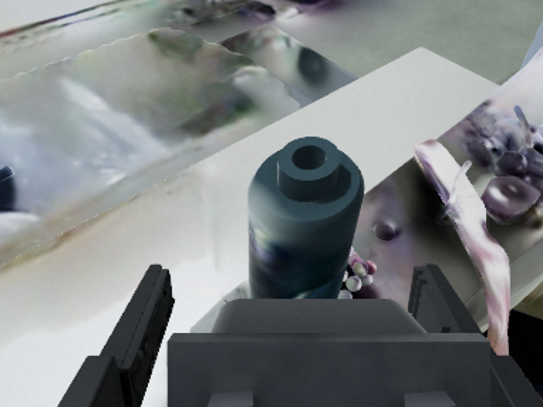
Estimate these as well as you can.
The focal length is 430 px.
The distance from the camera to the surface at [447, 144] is 10.6 inches.
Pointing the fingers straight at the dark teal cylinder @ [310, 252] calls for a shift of 0.2 inches right and 0.3 inches up.
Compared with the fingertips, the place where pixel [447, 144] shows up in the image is higher.
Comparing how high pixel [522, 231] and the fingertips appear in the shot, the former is higher.
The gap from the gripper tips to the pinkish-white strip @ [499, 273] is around 4.9 inches.
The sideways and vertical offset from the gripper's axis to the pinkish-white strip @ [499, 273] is 4.0 inches right and 1.7 inches down.
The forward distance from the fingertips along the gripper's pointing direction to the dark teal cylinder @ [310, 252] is 0.2 inches.
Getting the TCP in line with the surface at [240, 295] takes 0.9 inches left and 1.9 inches down.
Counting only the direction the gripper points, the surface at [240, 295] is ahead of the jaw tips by 2.1 inches.
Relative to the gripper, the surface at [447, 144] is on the right.
